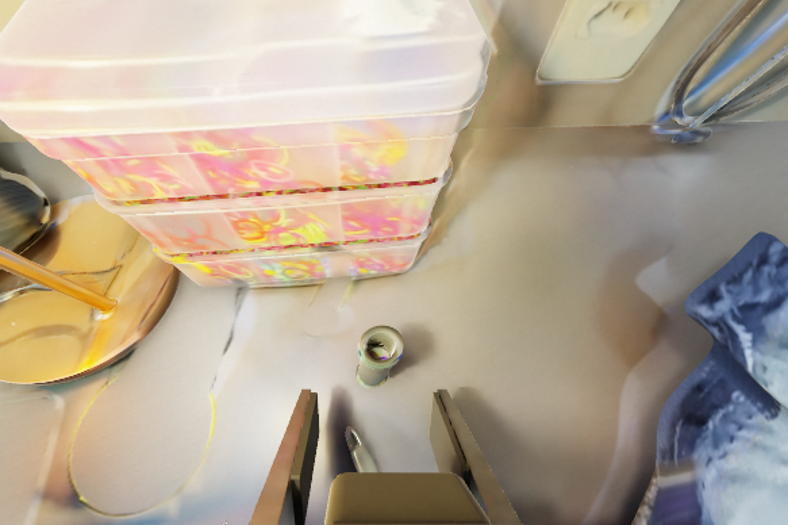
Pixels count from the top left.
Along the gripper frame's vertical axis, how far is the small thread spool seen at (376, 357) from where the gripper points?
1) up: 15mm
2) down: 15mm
1) up: 15mm
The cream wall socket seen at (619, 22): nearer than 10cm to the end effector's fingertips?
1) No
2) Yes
1) No
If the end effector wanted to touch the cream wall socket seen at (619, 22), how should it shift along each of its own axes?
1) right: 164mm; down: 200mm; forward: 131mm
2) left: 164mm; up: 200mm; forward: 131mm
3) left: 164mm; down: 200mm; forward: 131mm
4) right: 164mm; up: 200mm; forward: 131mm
4) right: 164mm; up: 200mm; forward: 131mm
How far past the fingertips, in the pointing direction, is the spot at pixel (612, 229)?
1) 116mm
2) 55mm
1) 116mm
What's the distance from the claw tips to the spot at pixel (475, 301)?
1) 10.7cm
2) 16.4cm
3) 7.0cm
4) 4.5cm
1) 10.7cm
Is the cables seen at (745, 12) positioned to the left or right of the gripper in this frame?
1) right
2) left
1) right
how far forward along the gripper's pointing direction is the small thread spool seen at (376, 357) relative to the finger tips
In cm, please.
2.2cm.
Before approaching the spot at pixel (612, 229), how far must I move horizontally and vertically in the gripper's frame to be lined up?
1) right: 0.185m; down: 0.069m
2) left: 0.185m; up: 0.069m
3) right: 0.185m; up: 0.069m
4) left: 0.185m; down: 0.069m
3) right: 0.185m; up: 0.069m
